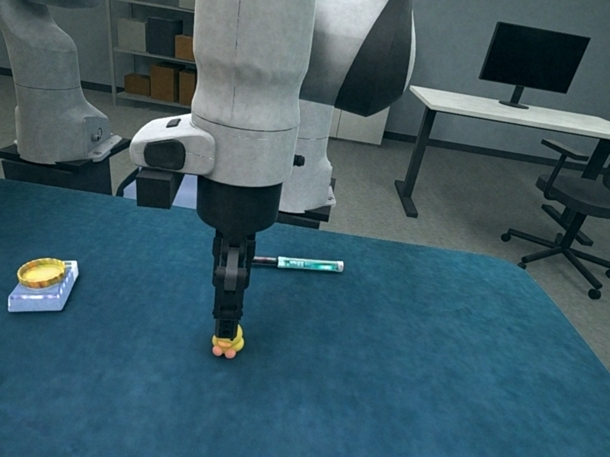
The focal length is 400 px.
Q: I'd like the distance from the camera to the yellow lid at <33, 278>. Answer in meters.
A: 0.47 m
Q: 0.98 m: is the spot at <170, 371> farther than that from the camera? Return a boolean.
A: false
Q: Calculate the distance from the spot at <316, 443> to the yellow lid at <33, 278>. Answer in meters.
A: 0.37 m
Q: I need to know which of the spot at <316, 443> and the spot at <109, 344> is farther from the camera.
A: the spot at <109, 344>
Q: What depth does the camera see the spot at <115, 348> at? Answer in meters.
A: 0.43 m
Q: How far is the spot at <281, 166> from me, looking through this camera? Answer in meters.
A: 0.33 m
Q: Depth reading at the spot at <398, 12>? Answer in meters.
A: 0.33 m
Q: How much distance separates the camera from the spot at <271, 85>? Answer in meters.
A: 0.29 m
